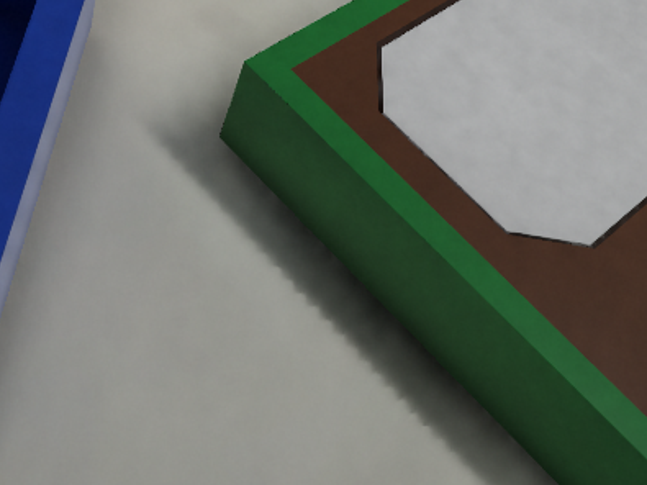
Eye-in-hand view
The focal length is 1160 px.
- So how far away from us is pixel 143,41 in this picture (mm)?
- 226 millimeters.
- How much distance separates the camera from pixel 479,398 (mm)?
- 201 millimeters.
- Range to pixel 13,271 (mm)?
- 188 millimeters.
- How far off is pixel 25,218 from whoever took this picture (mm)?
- 186 millimeters.
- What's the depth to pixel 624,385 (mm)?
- 185 millimeters.
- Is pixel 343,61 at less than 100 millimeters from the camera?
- Nope.
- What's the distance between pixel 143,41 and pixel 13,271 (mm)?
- 60 millimeters.
